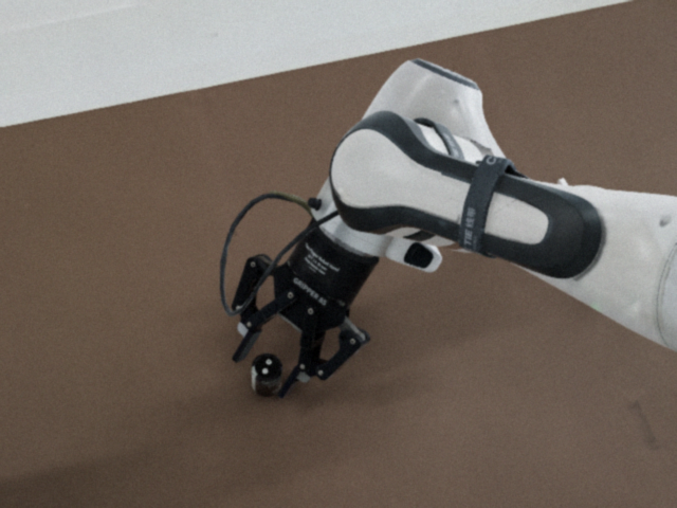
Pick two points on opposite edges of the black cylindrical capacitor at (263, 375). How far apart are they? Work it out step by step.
Actual size ≈ 3.0 cm
Endpoints: (251, 375), (282, 375)
Apparent size = 282 - 251 = 31 px
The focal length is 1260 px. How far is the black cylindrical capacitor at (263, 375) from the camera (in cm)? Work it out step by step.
Depth = focal length × actual size / apparent size = 1260 × 3.0 / 31 = 121.9 cm
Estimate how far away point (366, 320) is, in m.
1.313
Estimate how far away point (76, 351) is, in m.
1.276
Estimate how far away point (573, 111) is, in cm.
145.2
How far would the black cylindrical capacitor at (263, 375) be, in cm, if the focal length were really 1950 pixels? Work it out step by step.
Depth = focal length × actual size / apparent size = 1950 × 3.0 / 31 = 188.7 cm
